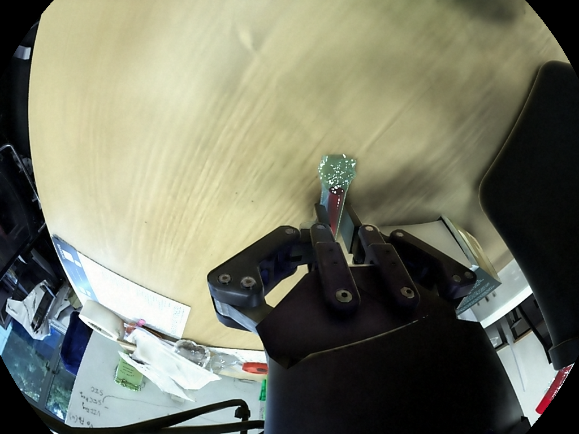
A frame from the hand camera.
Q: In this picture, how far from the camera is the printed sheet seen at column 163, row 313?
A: It's 0.317 metres away.
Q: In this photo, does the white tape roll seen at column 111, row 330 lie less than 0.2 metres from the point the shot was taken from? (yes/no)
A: No.
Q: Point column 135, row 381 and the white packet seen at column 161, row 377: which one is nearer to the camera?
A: The white packet seen at column 161, row 377, I think.
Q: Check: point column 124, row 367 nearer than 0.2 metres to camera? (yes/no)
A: No.
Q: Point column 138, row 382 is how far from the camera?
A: It's about 0.445 metres away.
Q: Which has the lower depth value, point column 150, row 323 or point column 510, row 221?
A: Point column 510, row 221 is closest.
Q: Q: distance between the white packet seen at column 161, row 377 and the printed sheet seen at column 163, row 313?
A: About 0.244 metres.
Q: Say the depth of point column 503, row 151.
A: Close to 0.112 metres.
